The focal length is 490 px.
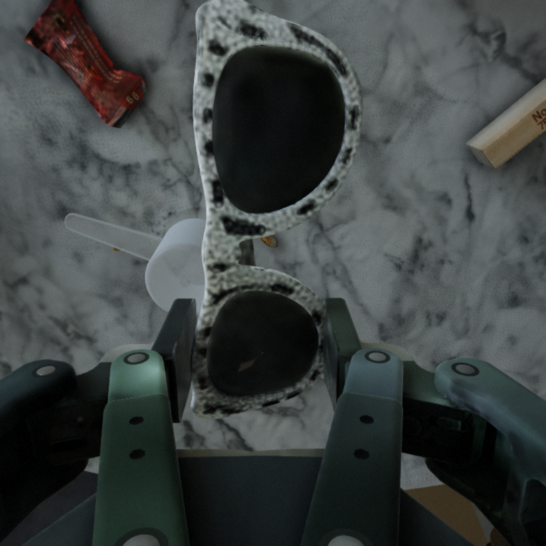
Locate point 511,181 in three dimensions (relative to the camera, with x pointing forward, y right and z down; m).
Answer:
(0.293, 0.144, -0.055)

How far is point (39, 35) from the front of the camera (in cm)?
25.6

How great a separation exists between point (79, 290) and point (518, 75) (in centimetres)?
29.7

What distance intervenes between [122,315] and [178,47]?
17.3cm

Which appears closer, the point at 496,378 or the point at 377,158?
the point at 496,378

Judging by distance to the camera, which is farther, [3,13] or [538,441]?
[3,13]

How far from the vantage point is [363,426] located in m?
0.082

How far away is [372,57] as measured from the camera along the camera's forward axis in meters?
0.267

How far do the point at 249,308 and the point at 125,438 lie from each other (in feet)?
0.204

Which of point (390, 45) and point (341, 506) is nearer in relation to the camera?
point (341, 506)

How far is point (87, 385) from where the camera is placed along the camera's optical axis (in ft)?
0.361

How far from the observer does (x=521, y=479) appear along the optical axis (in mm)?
89

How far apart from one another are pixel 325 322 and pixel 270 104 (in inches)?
2.49

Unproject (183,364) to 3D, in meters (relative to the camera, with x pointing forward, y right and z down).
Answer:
(0.132, -0.024, 0.025)

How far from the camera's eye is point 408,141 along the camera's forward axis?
0.284 meters

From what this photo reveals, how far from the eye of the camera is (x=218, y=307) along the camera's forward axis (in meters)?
0.133

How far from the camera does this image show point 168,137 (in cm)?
28.5

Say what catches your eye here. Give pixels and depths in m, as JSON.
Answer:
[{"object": "small red package", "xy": [102, 87], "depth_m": 0.262}, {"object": "sunglasses", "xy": [283, 165], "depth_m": 0.124}]
